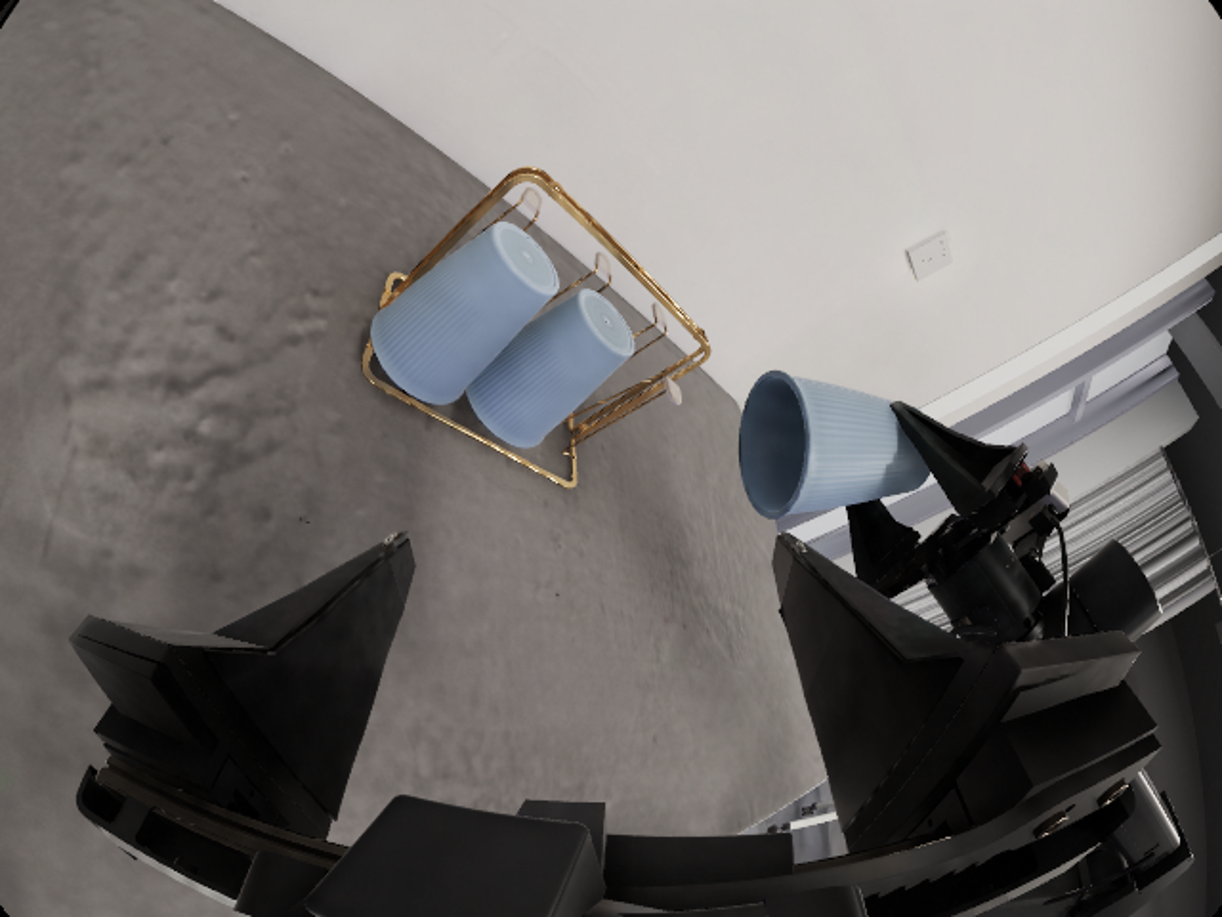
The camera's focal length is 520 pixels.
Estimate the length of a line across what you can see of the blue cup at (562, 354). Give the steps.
Physical size ≈ 12.6 cm
Edges: (486, 427), (613, 307)
Size in the image = √((613 − 486)² + (427 − 307)²) = 175 px
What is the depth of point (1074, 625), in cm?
20.0
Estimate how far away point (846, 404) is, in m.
0.262
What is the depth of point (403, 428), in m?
0.358
